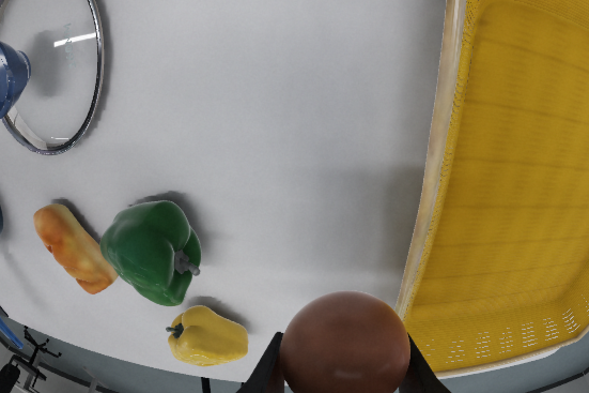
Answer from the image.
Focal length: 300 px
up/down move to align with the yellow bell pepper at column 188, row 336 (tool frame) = down by 10.5 cm
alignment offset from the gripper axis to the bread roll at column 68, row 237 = left by 26.4 cm, up by 0.1 cm
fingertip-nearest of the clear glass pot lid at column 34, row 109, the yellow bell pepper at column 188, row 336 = the yellow bell pepper
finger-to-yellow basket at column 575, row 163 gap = 25.6 cm
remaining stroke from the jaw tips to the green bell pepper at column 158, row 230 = 8.5 cm
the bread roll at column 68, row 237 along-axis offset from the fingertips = 10.3 cm
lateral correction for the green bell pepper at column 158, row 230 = left by 13.0 cm
